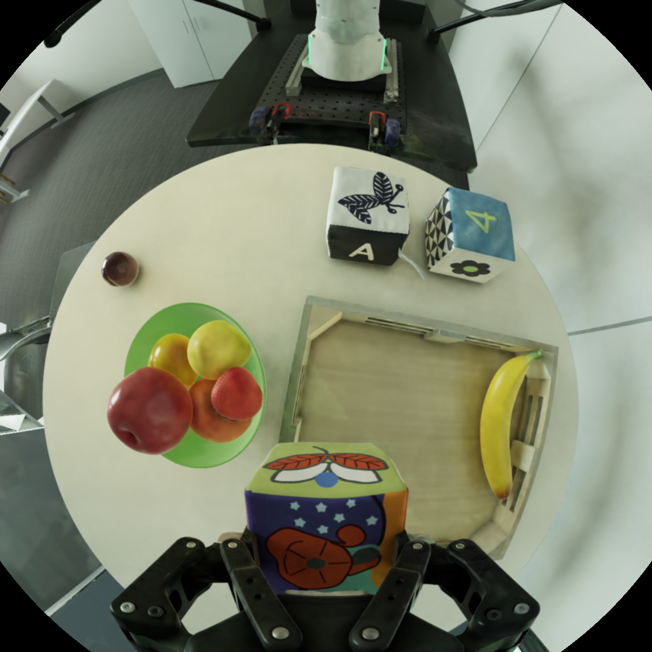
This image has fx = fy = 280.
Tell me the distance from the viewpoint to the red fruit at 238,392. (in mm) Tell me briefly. Approximately 205 mm.
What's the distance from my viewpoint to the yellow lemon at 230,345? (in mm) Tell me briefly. 224 mm.
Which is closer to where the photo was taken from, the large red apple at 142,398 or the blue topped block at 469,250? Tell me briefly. The large red apple is closer.
